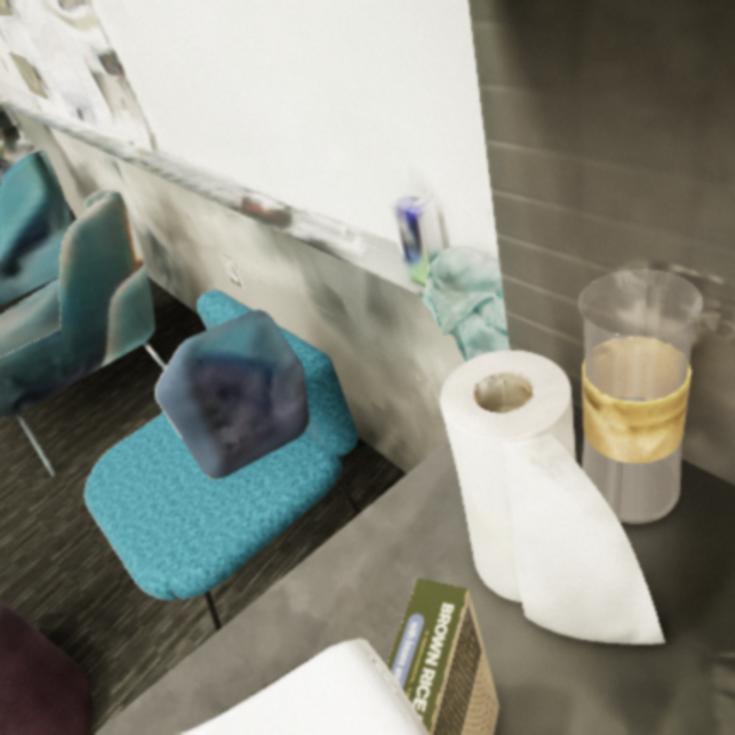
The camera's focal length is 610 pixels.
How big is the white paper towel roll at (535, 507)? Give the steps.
Real size ≈ 23.6 cm
Edges: (478, 357), (585, 639)
Size in the image = √((585 − 478)² + (639 − 357)²) = 302 px
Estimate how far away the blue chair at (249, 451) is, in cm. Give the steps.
Real size ≈ 55.2 cm
Edges: (158, 598), (316, 347)
Size in the image = √((316 − 158)² + (598 − 347)²) = 297 px
Depth = focal length × real size ÷ size in the image = 610 × 55.2 ÷ 297 = 113.4 cm
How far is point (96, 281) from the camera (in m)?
1.90
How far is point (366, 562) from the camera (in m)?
0.59
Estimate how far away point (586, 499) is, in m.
0.41
